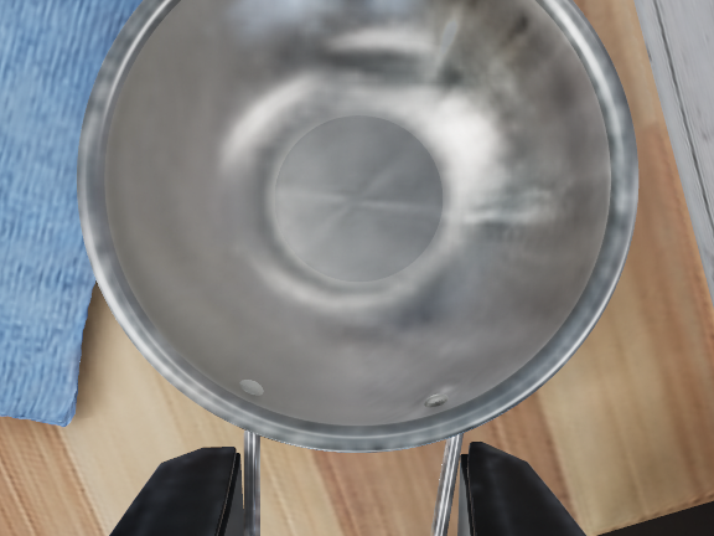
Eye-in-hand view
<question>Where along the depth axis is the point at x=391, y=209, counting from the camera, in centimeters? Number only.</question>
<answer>18.1</answer>
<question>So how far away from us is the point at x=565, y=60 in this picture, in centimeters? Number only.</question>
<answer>16.0</answer>
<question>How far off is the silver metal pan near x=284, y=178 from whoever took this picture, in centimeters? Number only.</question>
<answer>18.2</answer>
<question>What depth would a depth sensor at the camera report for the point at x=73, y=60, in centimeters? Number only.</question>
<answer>19.6</answer>
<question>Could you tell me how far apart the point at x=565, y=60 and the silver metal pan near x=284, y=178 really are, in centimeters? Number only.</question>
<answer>6.1</answer>
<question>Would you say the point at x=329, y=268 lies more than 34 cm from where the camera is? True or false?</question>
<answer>False.</answer>
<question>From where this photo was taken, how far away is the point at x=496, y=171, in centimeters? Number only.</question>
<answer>17.8</answer>
